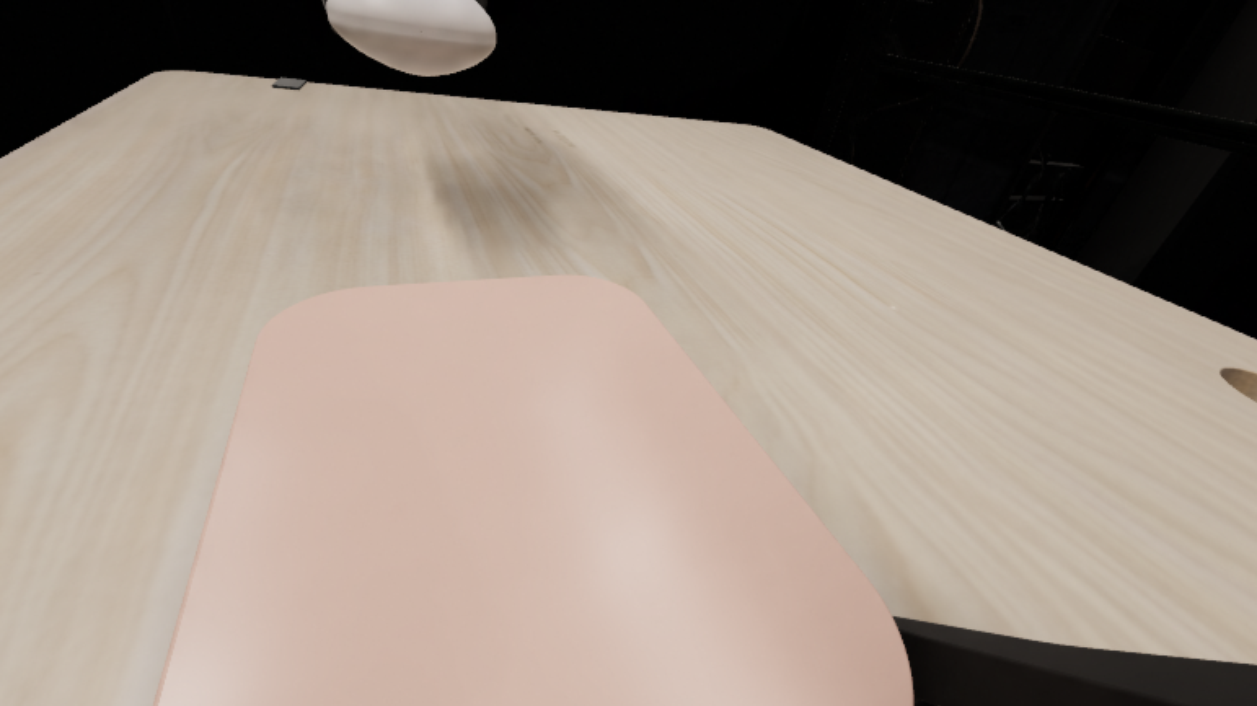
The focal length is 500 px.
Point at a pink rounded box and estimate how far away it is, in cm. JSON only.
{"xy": [465, 597], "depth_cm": 6.5}
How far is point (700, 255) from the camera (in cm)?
26.0
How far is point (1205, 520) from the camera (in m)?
0.153
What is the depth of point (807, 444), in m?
0.151
